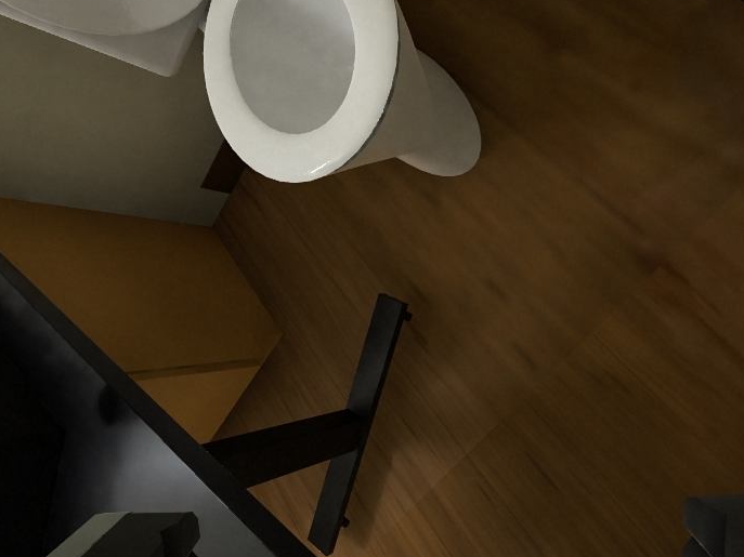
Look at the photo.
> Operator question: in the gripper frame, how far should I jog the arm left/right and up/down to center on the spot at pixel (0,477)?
The in-plane displacement from the gripper axis to the spot at pixel (0,477) amounts to 31.8 centimeters to the left and 13.2 centimeters down.
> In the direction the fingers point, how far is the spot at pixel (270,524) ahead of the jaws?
About 18.7 centimeters, forward only.
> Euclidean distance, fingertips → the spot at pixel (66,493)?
Close to 44.6 centimeters.
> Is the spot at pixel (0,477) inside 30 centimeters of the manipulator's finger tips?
no
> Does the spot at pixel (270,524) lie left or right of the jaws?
Should be left.
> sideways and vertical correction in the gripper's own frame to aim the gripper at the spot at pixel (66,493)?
To line the gripper up with the spot at pixel (66,493) in its own frame, it should move 28.7 centimeters to the left and 15.8 centimeters down.
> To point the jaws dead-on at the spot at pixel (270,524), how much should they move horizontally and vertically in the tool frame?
You'd move 8.6 centimeters to the left and 11.2 centimeters down.
